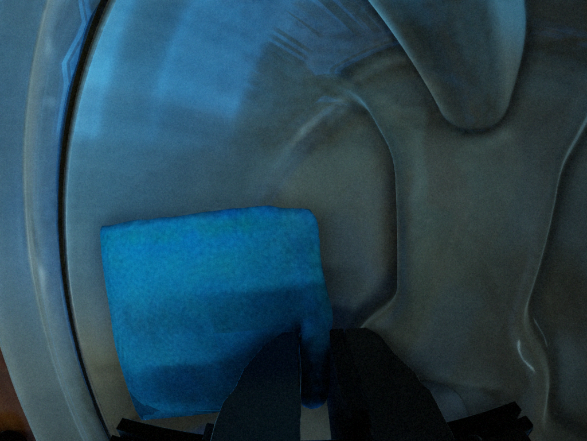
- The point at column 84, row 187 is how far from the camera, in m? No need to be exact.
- I'd say 0.08 m.
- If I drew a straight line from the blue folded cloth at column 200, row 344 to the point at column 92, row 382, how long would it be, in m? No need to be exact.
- Looks like 0.07 m.
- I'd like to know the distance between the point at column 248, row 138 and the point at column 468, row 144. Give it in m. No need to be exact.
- About 0.07 m apart.
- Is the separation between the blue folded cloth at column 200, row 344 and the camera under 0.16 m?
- Yes
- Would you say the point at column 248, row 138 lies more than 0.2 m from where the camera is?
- No
